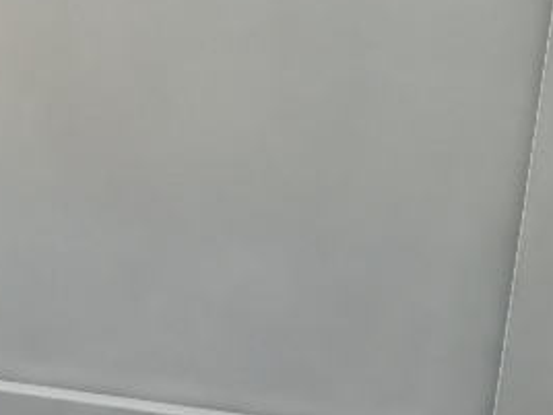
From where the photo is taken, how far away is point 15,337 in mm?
1977

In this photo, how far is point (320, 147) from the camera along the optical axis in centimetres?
192.9

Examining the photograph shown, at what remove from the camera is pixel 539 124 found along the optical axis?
190.6 centimetres

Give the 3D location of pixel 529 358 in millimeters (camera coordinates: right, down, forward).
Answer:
(109, 65, 1949)

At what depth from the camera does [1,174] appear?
1947mm

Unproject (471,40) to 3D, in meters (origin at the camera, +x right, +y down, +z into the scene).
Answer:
(0.082, -0.070, 1.903)

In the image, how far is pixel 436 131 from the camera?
1921mm

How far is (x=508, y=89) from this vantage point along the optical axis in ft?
6.268

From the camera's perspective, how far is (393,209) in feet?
6.355

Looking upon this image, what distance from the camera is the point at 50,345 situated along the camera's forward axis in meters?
1.977

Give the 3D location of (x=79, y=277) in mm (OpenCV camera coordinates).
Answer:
(-85, 30, 1963)

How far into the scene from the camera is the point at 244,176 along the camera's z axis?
1.937 m
